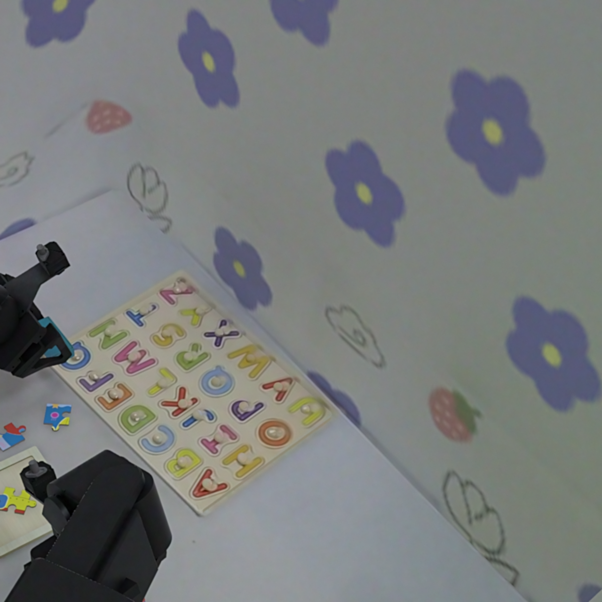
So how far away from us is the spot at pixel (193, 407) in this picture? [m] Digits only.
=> 1.42
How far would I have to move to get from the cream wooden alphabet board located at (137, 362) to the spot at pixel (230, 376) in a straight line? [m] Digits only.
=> 0.11
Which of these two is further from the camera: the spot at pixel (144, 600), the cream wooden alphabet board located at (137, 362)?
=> cream wooden alphabet board located at (137, 362)
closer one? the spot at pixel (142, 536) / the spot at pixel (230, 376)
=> spot at pixel (142, 536)
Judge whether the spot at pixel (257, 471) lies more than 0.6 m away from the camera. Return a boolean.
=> true
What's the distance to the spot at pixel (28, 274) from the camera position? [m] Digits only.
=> 1.32
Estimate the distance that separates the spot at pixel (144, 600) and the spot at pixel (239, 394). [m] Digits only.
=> 0.29
